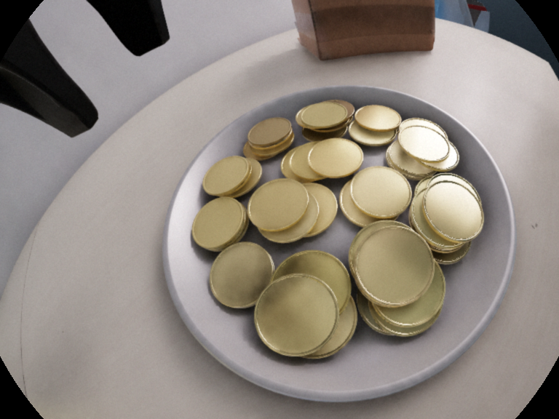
Where along the depth axis is the surface at [314, 276], counting from the camera?

0.086 metres.

The gold coin at [223, 180] is how far from the camera?

0.135 metres.

the surface at [177, 273] further from lens than the surface at [299, 30]

No.

Does the surface at [284, 85] sit beyond the 0.14 metres mark from the camera?

Yes.

Between the gold coin at [223, 180] and the surface at [299, 30], what's the distance?

0.330 metres.

For this image, is the camera closer to the surface at [134, 311] or not, when compared with the surface at [388, 36]?

Yes.

